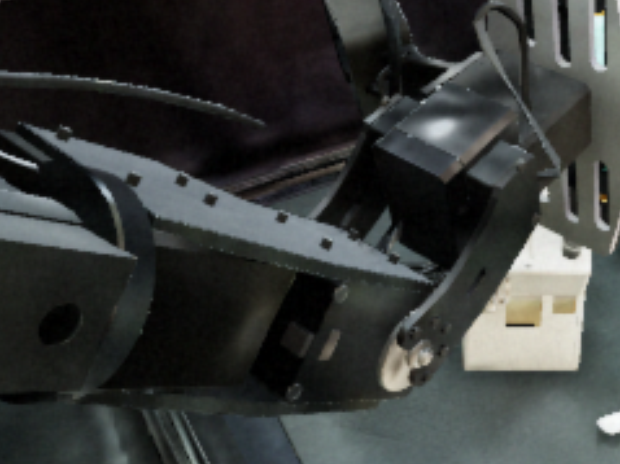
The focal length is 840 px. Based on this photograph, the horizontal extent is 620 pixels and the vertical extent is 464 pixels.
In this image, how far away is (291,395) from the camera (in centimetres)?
21.4

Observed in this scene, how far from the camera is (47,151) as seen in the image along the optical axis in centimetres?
20.2

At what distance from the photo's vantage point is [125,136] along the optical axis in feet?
2.168

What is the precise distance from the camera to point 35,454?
1.782 ft

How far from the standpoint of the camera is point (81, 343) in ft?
0.533

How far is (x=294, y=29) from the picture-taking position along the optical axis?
0.663 metres

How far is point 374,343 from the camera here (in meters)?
0.232

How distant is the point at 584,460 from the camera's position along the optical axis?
473mm

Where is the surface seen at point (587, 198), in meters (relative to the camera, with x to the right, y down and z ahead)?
(0.111, -0.013, 0.322)

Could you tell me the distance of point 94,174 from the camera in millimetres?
174
